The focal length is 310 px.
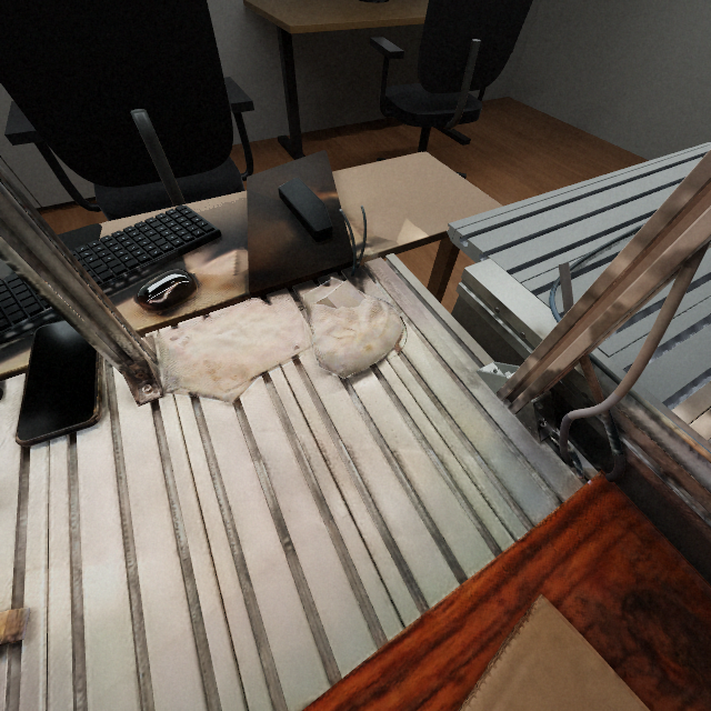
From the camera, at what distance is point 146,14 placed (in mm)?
674

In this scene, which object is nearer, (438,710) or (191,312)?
(438,710)

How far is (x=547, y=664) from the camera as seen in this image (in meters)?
0.229

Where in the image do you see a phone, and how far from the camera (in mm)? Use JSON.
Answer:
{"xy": [59, 381], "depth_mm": 347}

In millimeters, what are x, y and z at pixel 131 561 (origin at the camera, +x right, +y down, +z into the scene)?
(-195, 180, 273)

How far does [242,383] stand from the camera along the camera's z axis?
36.0 cm

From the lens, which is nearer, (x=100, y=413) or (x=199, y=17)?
(x=100, y=413)

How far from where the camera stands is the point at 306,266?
47.7cm

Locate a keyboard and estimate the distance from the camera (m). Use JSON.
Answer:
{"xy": [177, 240], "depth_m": 0.503}

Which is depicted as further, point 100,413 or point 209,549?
point 100,413

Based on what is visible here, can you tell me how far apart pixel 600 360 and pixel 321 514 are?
0.308 meters

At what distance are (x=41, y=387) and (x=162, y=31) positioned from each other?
0.850 m

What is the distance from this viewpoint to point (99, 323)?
28.5 centimetres

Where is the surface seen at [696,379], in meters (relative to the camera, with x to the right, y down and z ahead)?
(0.341, 0.024, 0.313)

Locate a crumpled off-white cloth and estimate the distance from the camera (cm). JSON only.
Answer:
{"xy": [360, 341], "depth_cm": 37.7}

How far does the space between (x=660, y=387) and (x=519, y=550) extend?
0.201m

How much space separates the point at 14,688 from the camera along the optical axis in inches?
8.93

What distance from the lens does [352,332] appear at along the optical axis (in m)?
0.381

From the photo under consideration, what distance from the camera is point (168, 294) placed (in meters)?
0.431

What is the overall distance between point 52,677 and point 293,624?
0.170 metres

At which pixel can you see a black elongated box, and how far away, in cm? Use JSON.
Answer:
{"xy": [317, 227], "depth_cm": 50.1}
